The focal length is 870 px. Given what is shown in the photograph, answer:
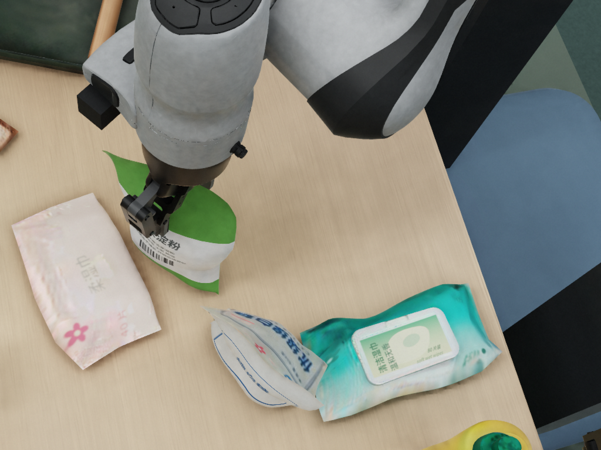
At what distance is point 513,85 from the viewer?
79.94 inches

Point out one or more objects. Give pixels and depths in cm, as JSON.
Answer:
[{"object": "teal wipes pack", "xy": [395, 351], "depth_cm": 91.1}]

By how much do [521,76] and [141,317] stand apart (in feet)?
4.60

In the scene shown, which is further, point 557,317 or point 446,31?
point 557,317

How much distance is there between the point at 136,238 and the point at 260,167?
185mm

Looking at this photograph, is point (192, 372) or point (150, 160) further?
point (192, 372)

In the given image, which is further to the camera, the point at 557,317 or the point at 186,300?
the point at 557,317

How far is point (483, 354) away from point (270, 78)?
0.42m

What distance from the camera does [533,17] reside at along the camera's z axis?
3.856ft

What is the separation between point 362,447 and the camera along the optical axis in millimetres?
922

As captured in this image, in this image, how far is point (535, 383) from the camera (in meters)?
1.19

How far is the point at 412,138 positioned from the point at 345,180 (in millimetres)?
107

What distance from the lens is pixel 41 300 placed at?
0.90 meters

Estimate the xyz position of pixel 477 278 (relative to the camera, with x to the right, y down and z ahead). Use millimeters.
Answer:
(207, 63, 1021)

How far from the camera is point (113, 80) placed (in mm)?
653

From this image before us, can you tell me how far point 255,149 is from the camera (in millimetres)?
1036

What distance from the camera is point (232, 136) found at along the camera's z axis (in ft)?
2.12

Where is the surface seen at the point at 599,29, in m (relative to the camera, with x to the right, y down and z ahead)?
(0.733, -0.480, 2.140)
